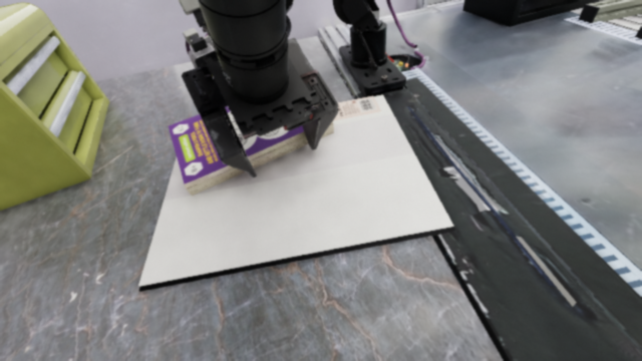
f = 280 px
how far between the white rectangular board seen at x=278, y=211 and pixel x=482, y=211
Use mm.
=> About 208 millimetres
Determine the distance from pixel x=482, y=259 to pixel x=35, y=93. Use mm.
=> About 595 millimetres
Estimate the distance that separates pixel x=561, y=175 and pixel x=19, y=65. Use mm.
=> About 673 millimetres
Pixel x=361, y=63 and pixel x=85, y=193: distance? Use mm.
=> About 464 millimetres
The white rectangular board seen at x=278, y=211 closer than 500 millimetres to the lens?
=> Yes
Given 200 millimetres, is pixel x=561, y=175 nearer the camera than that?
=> No
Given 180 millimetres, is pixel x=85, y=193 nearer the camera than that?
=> No
